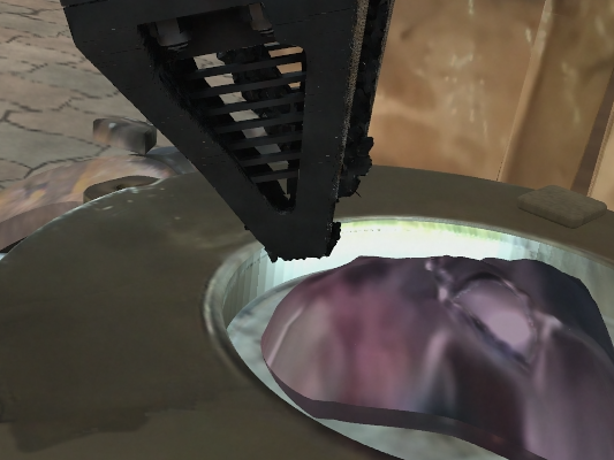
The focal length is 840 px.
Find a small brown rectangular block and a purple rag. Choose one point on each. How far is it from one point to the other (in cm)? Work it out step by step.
Small brown rectangular block: pixel (547, 205), depth: about 40.2 cm
Purple rag: pixel (489, 332), depth: about 29.3 cm
Offset in the image plane: about 6.1 cm
Depth offset = 40.2 - 29.3 = 10.9 cm
Total distance = sqrt(offset in the image plane^2 + depth offset^2) = sqrt(6.1^2 + 10.9^2) = 12.5 cm
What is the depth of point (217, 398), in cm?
22.4
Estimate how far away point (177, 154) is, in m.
0.819
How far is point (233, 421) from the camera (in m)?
0.216
